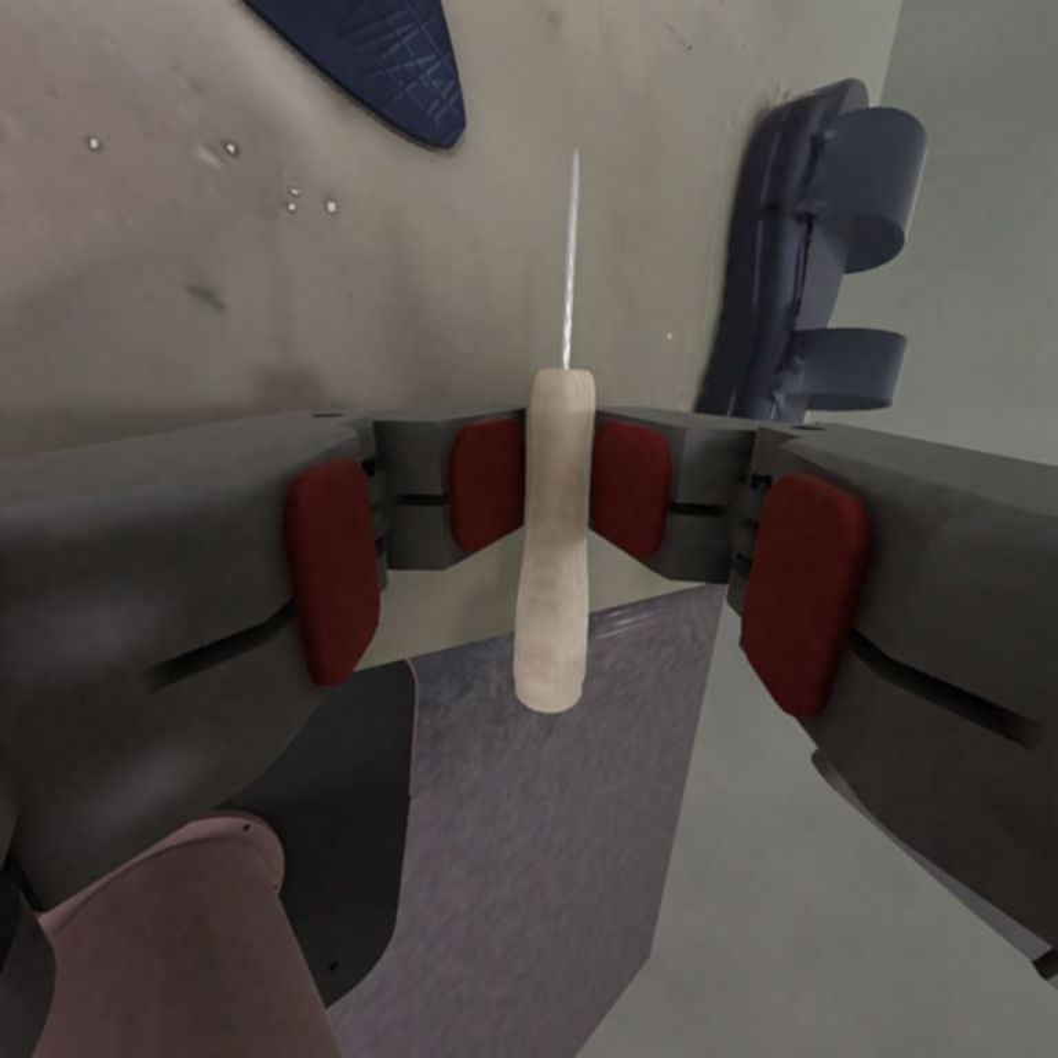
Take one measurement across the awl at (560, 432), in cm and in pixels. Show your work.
True size ≈ 14.7 cm
Opposite edges: (546, 712), (576, 146)
Size in pixels = √((576 − 546)² + (712 − 146)²) = 567 px
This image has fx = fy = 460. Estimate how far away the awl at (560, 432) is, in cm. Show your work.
Depth = focal length × true size / size in pixels = 460 × 14.7 / 567 = 11.9 cm
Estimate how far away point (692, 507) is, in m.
0.10
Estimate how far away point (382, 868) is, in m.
0.57
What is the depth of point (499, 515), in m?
0.12
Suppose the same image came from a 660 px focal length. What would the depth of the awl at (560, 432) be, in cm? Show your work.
Depth = focal length × true size / size in pixels = 660 × 14.7 / 567 = 17.1 cm
